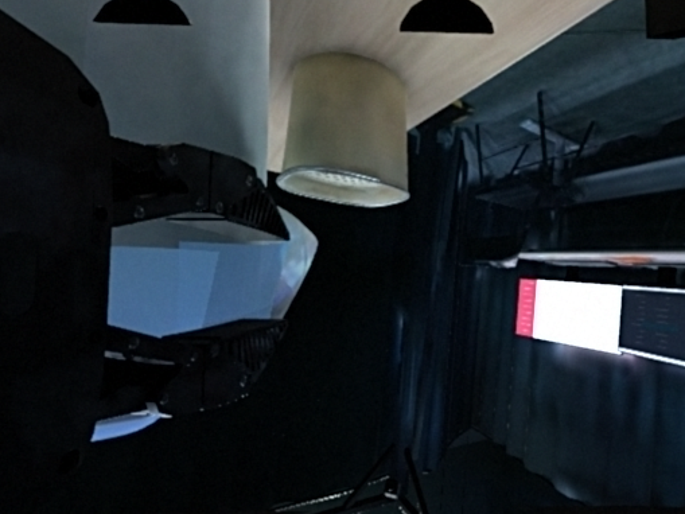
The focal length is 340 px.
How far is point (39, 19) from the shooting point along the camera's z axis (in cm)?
16.5

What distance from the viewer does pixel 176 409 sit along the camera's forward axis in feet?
0.401

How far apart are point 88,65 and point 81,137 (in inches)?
4.78

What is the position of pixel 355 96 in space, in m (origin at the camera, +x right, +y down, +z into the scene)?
(0.028, -0.164, 0.354)

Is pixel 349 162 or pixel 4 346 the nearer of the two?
pixel 4 346

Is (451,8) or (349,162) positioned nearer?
(451,8)

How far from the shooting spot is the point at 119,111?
174 mm

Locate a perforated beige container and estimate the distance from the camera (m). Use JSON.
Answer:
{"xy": [294, 179], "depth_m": 0.460}

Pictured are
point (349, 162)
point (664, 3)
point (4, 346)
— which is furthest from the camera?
point (349, 162)

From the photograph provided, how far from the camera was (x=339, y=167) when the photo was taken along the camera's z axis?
34.6 cm

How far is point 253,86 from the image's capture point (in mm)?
214

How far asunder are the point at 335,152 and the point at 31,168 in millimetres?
297

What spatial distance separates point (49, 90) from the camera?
0.071 m

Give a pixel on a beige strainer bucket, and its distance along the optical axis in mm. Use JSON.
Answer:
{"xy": [341, 104], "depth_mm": 352}

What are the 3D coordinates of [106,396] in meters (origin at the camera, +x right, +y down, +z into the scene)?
(-0.057, 0.037, 0.103)

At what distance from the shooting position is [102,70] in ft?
0.565

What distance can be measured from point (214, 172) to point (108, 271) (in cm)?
7.1

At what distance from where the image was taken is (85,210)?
0.253 ft

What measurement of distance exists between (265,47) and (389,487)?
6.406 feet
